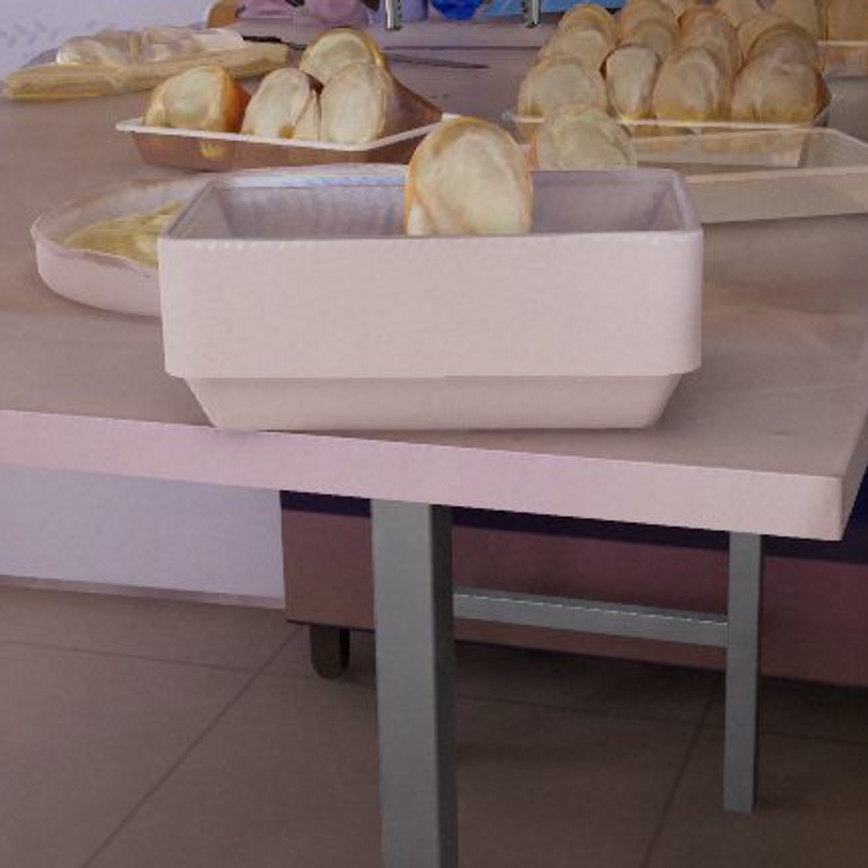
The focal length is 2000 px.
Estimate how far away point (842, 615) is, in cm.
237.3
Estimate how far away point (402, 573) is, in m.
1.060
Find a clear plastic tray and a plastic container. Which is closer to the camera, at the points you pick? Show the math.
Clear plastic tray: at (738, 163), depth ≈ 123.0 cm
Plastic container: at (328, 338), depth ≈ 77.0 cm
Comparison: 77.0 < 123.0
Closer to the camera: plastic container
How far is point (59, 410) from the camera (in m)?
0.839
